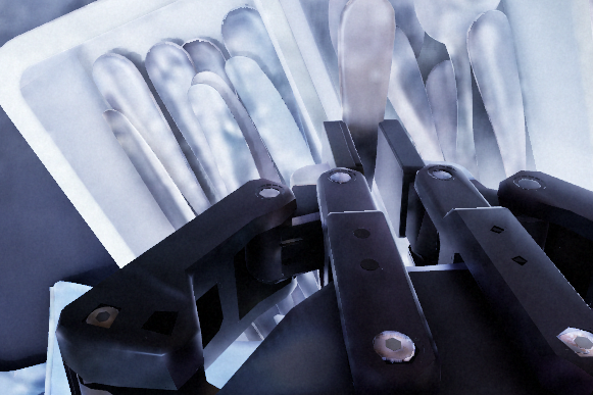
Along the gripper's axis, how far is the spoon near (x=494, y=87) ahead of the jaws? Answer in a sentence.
Depth-wise, along the approach, the spoon near (x=494, y=87) lies in front of the fingers by 49 mm.
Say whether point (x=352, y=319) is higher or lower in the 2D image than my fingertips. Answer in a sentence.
In the 2D image, point (x=352, y=319) appears lower than the fingertips.
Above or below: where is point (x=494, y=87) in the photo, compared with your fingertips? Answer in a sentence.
In the photo, point (x=494, y=87) is above the fingertips.
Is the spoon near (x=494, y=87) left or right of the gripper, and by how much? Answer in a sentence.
The left/right gap between the gripper fingers and the spoon near (x=494, y=87) measures 64 mm right.
